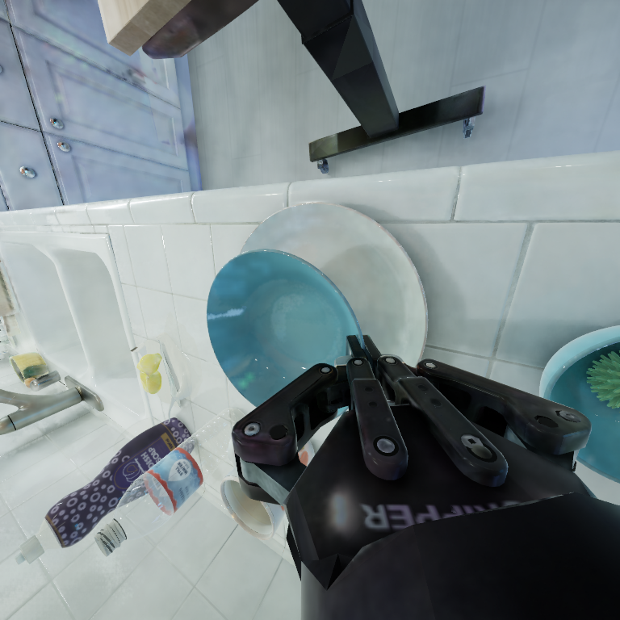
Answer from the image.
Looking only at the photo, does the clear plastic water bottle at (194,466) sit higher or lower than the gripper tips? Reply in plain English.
The clear plastic water bottle at (194,466) is lower in the photo.
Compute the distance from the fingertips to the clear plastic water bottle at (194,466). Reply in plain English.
From the end effector fingertips to the clear plastic water bottle at (194,466) it is 286 mm.
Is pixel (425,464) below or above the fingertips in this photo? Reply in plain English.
In the photo, pixel (425,464) is below the fingertips.
